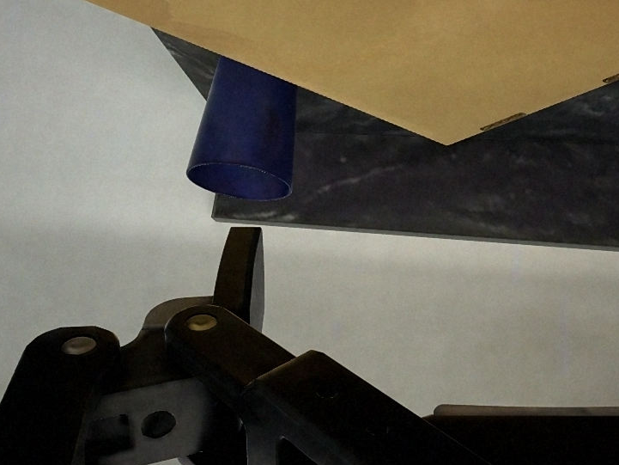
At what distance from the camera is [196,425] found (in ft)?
0.367

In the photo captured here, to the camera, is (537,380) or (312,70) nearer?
(312,70)

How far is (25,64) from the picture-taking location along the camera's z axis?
0.839 metres

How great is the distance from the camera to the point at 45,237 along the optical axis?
76.4 cm

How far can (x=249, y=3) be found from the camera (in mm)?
359

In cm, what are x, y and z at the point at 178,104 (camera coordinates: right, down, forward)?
(-14.8, -14.5, 77.7)

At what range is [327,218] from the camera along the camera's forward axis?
0.684m

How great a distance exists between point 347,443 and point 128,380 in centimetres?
4.2

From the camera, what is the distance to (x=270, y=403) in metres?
0.089

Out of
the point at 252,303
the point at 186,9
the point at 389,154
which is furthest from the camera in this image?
the point at 389,154

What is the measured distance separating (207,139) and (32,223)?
361 millimetres

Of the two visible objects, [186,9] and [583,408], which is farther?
[186,9]

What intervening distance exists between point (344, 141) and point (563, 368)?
0.297 meters

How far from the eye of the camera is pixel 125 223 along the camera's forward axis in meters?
0.748

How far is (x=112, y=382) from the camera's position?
0.350 feet

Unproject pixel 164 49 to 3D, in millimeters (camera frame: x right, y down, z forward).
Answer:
(-170, -214, 802)

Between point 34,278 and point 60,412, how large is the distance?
28.07 inches
